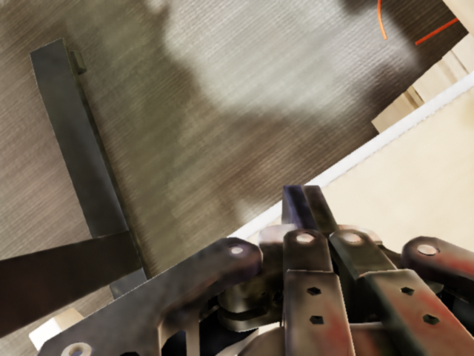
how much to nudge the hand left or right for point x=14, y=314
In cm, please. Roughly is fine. Left 26 centimetres.
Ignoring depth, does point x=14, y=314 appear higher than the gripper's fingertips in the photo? No.
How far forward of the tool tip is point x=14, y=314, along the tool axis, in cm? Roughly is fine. 27 centimetres.
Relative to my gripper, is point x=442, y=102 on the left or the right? Right.
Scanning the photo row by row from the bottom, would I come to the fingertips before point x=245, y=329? No.
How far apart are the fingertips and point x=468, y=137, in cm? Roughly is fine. 14 centimetres.
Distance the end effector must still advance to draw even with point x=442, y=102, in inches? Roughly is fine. 4 inches.
